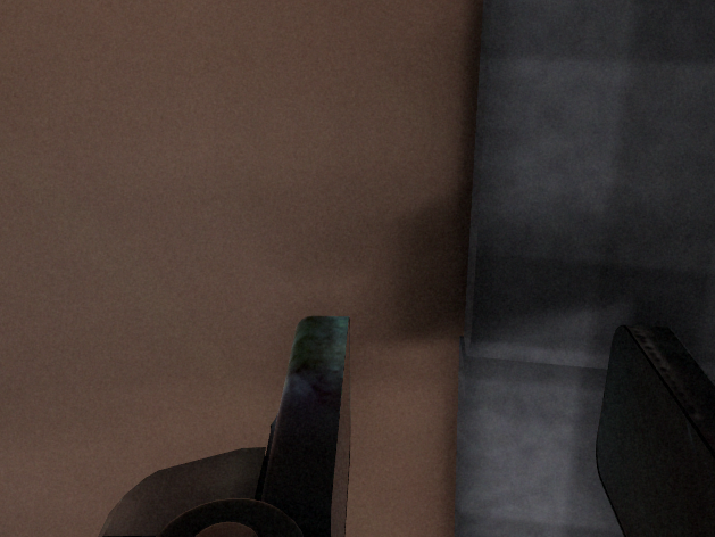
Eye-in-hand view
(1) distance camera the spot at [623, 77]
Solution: About 8.8 cm.
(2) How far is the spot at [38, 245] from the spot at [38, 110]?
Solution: It's about 2.3 cm.
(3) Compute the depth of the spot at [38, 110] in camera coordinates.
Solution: The camera is 11.4 cm from the spot at [38, 110].
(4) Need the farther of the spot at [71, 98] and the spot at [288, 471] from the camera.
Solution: The spot at [71, 98] is deeper.
